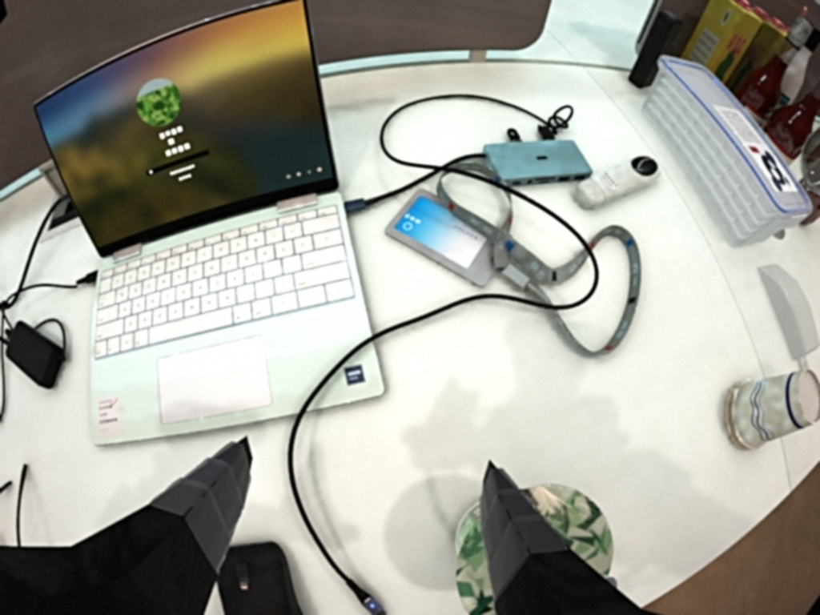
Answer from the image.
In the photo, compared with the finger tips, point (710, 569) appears lower.
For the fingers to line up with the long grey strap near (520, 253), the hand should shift 11.4 cm right.
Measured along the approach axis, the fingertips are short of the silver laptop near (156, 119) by 24.1 cm.
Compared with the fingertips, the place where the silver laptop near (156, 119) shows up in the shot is higher.
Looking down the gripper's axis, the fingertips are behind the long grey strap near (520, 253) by 26.3 cm.
